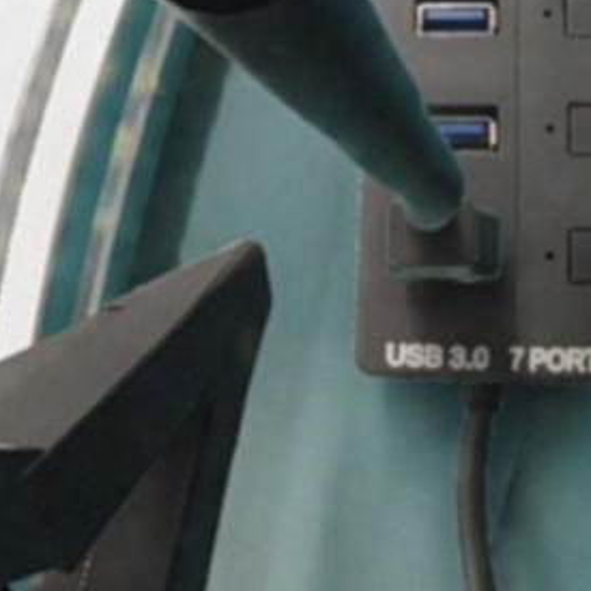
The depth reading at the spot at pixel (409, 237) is 3 inches.
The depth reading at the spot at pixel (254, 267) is 4 inches.
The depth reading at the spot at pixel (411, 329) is 4 inches.
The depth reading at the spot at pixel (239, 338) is 3 inches.
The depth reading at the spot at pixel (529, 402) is 5 inches.
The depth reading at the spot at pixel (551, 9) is 4 inches.
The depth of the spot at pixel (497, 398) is 4 inches.
